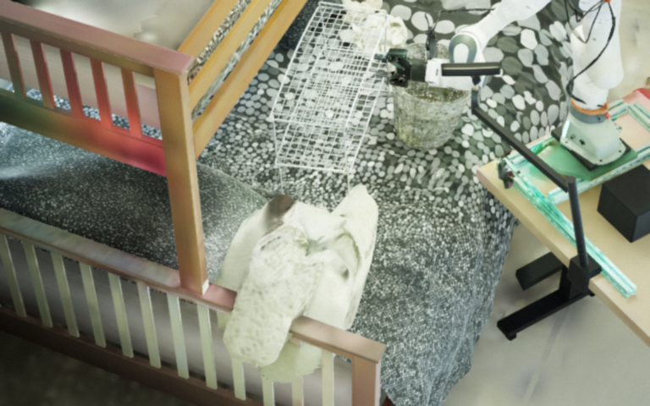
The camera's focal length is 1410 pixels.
i need the depth for the point at (206, 42)
(in feet) Just the number. -> 12
If I'm looking through this camera, how far away is the point at (432, 127) in feet? Just the number. -> 15
Quick one: depth of the off-white blanket @ (304, 246) in feet? Just the number. -> 14
Which of these is closer to the viewer: the point at (215, 245) or the point at (520, 251)? -> point at (215, 245)
please estimate depth for the point at (410, 247)
(in feet) Just the number. -> 15
From the camera, how far is the point at (453, 313) in feet? Just the number. -> 15
Along the viewing direction, how far away is the point at (575, 261) in feet? Just the number. -> 14
